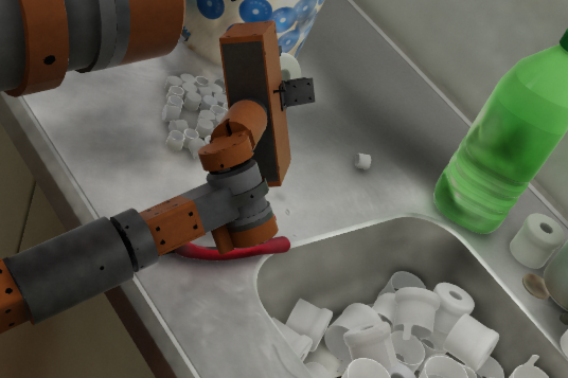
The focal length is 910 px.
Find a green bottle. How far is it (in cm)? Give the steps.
Location: (507, 163)
Edge pixels: (459, 224), (566, 51)
Size in the image = √((566 - 459)² + (224 - 51)²) = 203 px
True size ≈ 27.1 cm
Depth = focal length × true size / size in the image = 910 × 27.1 / 203 = 121.5 cm
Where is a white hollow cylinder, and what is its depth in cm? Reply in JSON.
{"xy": [442, 375], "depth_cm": 110.5}
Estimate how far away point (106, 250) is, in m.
0.715
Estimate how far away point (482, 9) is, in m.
1.401
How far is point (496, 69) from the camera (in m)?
1.402
